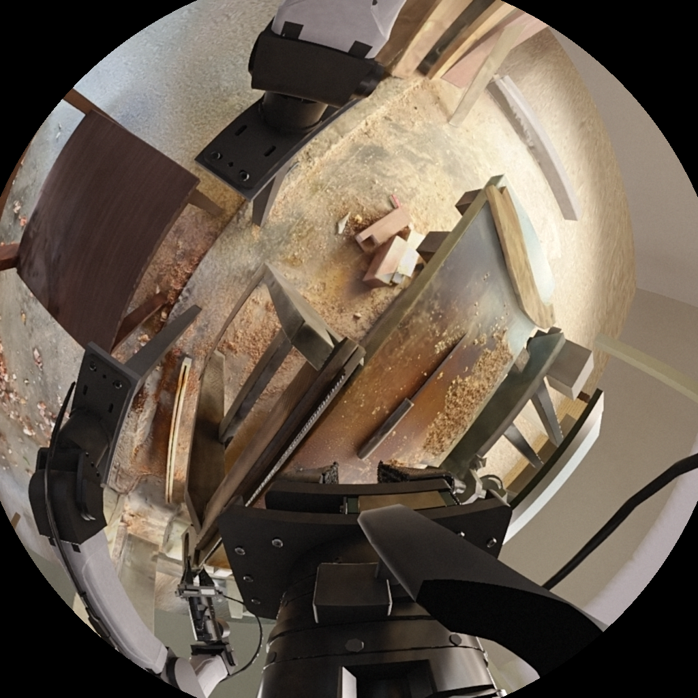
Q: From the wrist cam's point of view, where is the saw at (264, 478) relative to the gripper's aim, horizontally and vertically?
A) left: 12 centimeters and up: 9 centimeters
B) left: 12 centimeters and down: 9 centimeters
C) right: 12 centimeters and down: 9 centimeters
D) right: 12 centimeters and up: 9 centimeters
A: B
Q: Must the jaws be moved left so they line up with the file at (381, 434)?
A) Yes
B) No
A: B
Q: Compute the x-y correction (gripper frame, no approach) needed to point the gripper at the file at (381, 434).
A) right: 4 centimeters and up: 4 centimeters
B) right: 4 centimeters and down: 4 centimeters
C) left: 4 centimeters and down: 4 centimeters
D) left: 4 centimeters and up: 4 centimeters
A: B
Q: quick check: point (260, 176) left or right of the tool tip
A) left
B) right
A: A
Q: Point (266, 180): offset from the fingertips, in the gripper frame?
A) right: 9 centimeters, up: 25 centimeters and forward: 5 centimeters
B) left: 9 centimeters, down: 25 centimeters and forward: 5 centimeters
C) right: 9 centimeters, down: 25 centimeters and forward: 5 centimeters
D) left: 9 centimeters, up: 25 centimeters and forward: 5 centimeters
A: D
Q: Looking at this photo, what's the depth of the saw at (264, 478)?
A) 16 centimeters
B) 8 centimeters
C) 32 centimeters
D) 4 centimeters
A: C
